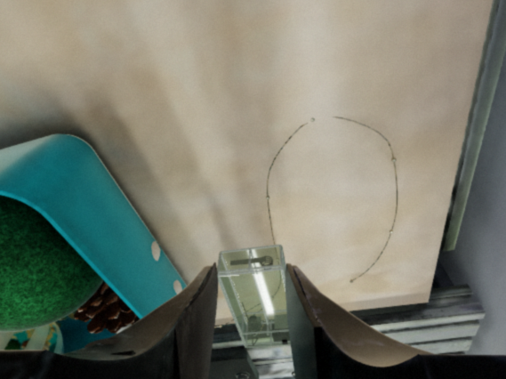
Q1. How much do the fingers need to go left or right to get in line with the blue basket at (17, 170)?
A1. 0.092 m to the left.

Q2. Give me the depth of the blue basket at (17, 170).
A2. 0.122 m.

